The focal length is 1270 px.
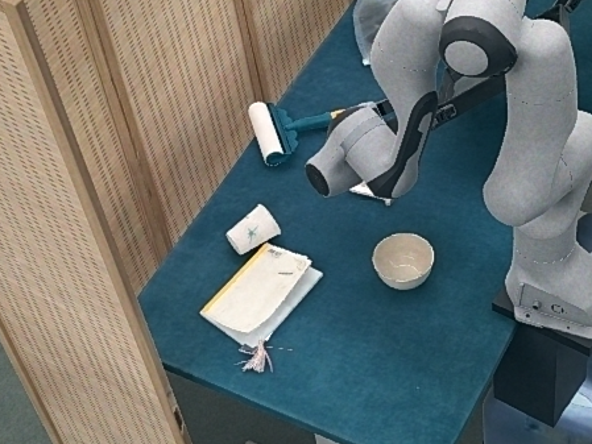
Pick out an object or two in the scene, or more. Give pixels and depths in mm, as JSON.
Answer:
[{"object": "white book", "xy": [253, 290], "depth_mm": 2506}, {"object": "cream bowl", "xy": [405, 256], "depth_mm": 2509}, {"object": "white paper cup", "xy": [256, 228], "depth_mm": 2551}]

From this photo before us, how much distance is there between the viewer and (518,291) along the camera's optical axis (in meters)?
2.341

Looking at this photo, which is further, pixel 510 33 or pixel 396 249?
pixel 396 249

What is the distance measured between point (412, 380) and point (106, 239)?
671 millimetres

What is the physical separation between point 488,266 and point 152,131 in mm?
875

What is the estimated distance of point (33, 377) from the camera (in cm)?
275.3

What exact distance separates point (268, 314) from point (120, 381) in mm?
315

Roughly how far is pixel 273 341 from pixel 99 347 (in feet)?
1.083

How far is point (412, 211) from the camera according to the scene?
2.601 m

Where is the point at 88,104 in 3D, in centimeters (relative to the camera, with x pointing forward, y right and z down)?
(266.7, -43.5, -24.7)

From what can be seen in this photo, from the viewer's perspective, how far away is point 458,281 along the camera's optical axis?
8.112 feet

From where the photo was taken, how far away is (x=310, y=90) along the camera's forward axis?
112.90 inches

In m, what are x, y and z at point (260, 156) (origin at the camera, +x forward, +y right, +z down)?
(2.756, -0.077, -0.143)

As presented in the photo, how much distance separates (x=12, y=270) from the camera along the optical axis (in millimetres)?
2383

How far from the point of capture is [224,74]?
10.272 ft

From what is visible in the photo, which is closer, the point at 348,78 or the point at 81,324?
the point at 81,324

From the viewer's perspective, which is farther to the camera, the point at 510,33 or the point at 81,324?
the point at 81,324

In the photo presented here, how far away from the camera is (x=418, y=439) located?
89.03 inches
